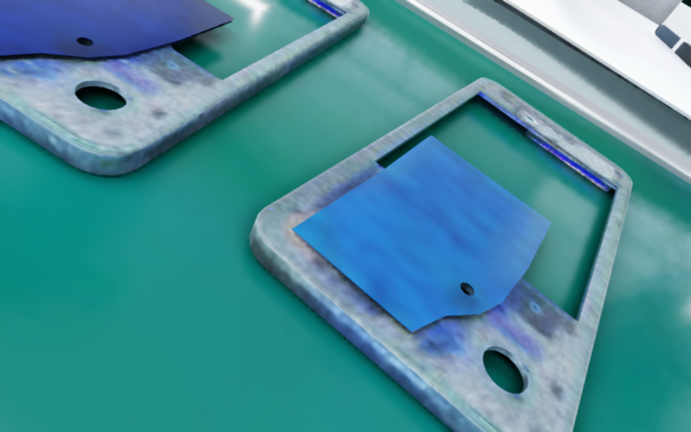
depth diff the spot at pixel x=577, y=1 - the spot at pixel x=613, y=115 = 108 mm
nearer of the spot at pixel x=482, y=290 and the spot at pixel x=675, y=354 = The spot at pixel x=482, y=290
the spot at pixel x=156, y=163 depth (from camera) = 116 mm
